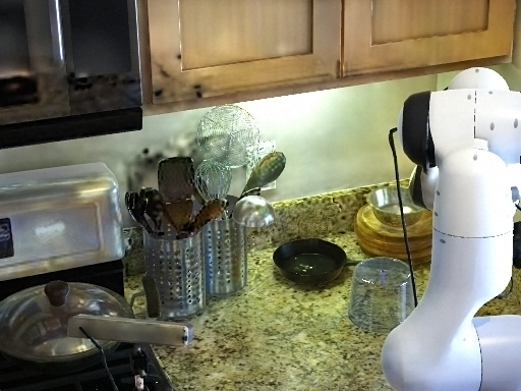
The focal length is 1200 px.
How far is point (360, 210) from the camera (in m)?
2.675
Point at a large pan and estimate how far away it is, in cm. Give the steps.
Pixel: (56, 366)
Opposite edges: (11, 362), (95, 363)
Size in the image = √((95 - 11)² + (363 - 362)²) = 84 px
True size ≈ 15.1 cm
Distance from the camera = focal length × true size / size in the image = 1200 × 15.1 / 84 = 215.7 cm
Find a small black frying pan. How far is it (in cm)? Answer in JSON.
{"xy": [324, 264], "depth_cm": 261.0}
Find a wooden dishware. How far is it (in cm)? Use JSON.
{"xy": [360, 233], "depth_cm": 262.1}
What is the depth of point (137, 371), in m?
1.721
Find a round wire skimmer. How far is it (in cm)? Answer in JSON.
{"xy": [232, 107], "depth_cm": 250.7}
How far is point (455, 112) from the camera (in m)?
1.669
